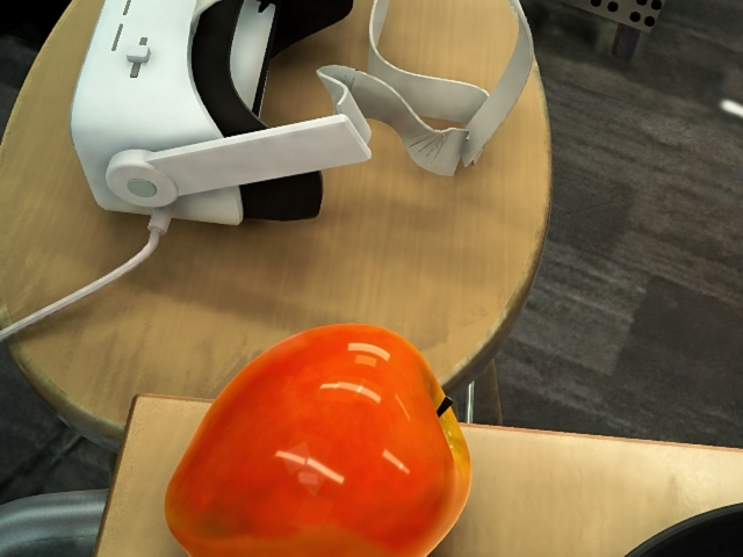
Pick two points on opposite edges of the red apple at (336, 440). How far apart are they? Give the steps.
Physical span: about 8.0 cm
Endpoints: (190, 440), (465, 440)
Apparent span = 465 - 190 = 275 px
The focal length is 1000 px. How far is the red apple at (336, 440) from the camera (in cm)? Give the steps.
Depth = focal length * physical span / apparent span = 1000 * 8.0 / 275 = 29.1 cm
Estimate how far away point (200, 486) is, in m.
0.276
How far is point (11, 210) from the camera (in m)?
0.521
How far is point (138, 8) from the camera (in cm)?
48.8
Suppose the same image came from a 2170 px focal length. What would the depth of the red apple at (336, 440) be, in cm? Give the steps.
Depth = focal length * physical span / apparent span = 2170 * 8.0 / 275 = 63.1 cm
